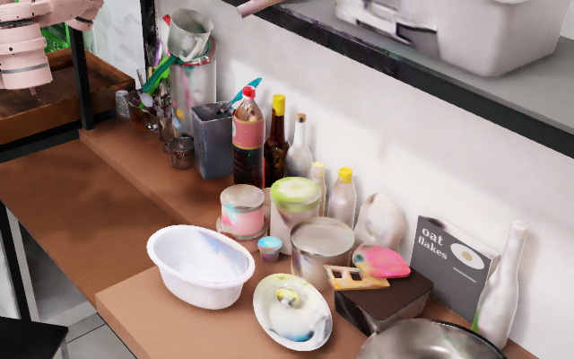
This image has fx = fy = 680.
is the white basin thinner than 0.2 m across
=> Yes
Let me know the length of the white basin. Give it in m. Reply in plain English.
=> It measures roughly 0.22 m.
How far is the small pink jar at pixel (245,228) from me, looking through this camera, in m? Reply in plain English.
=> 1.51 m.
